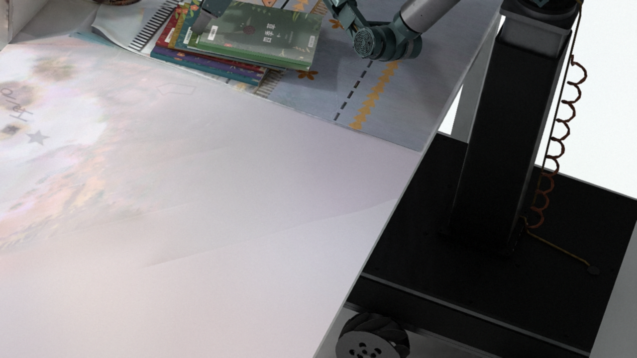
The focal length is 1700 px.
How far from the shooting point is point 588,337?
3661 millimetres

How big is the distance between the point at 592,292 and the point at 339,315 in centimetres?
60.5

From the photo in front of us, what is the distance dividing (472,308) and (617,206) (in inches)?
21.46

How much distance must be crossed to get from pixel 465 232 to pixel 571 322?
1.063ft

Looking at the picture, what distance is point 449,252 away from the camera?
3808mm

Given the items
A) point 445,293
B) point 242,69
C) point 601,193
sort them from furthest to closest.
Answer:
1. point 601,193
2. point 445,293
3. point 242,69

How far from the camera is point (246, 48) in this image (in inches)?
133.84

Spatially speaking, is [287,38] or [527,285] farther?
[527,285]

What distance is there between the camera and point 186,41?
3439 mm

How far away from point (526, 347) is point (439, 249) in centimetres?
30.0

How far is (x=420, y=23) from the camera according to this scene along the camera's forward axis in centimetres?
311.1

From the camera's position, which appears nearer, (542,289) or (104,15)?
(104,15)

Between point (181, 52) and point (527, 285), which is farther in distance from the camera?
point (527, 285)

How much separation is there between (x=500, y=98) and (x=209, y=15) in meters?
0.657

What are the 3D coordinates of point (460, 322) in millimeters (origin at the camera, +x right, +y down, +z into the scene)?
(311, 315, 3714)

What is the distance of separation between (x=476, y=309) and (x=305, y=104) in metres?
0.634

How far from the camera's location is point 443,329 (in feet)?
12.286

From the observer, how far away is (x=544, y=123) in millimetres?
3675

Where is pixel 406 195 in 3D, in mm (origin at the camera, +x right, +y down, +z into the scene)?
(205, 39, 3937)

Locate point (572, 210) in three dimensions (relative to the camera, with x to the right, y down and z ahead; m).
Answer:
(0.595, 0.073, 3.980)

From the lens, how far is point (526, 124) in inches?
141.76

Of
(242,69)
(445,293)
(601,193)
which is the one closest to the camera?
(242,69)

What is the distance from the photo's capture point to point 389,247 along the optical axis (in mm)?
3792
